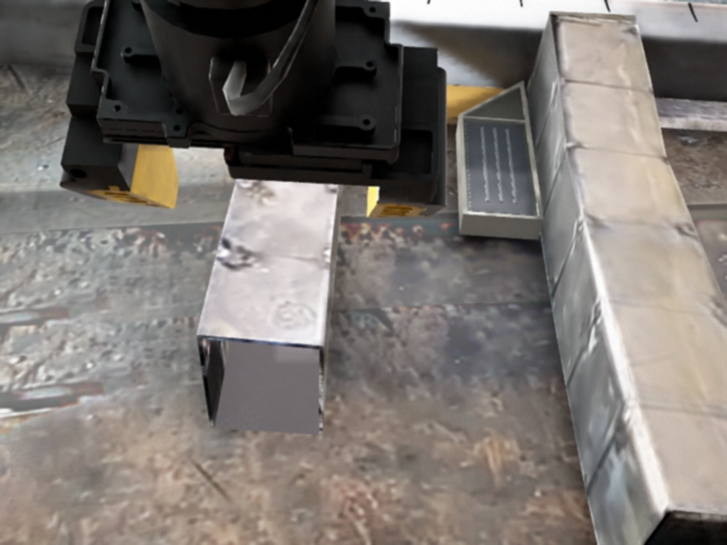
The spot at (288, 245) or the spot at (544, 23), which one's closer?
the spot at (288, 245)
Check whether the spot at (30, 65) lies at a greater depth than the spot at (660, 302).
yes
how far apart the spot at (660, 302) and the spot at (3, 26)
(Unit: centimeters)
40.3 cm
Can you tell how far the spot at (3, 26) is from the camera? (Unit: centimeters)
48.2 cm
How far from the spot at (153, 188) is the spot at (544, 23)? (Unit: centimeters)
26.4 cm
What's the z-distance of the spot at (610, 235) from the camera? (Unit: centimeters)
33.4 cm
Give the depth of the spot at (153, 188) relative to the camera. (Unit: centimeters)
32.5 cm
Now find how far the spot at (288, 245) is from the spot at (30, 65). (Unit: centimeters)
27.1 cm
